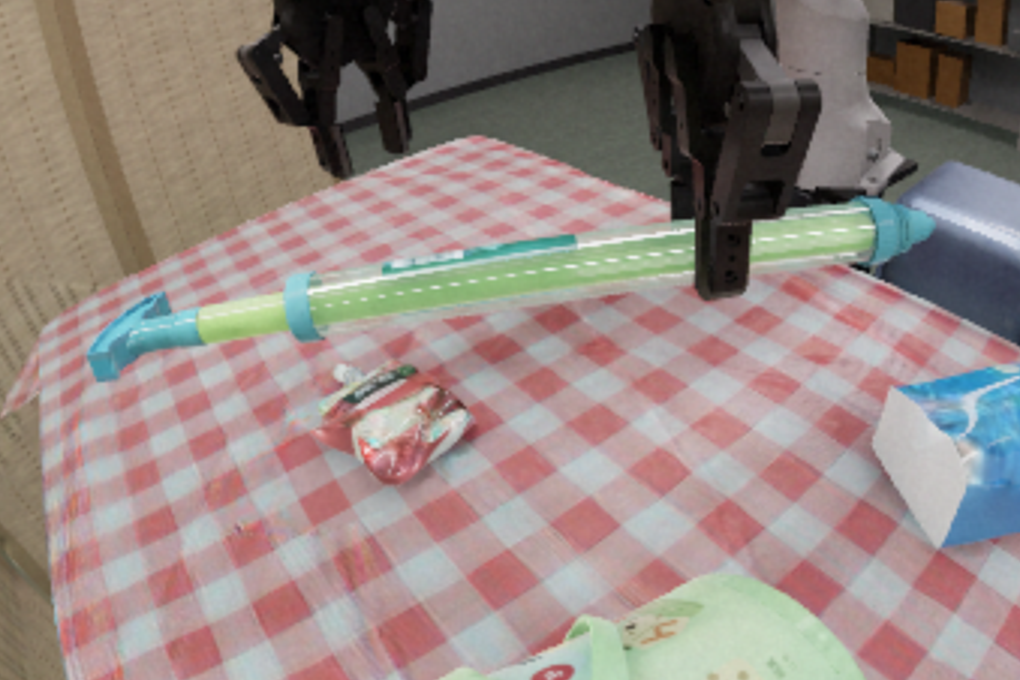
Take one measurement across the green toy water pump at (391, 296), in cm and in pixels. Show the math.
Physical size ≈ 2.6 cm
Edge pixels: (386, 262), (396, 324)
Size in pixels = √((396 − 386)² + (324 − 262)²) = 63 px
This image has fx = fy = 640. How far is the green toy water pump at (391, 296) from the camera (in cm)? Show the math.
Distance from the camera = focal length × physical size / size in pixels = 640 × 2.6 / 63 = 26.4 cm
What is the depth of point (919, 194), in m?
0.605
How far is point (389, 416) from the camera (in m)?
0.422
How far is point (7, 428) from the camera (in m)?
0.826
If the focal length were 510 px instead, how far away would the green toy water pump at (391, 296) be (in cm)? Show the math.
Distance from the camera = focal length × physical size / size in pixels = 510 × 2.6 / 63 = 21.0 cm
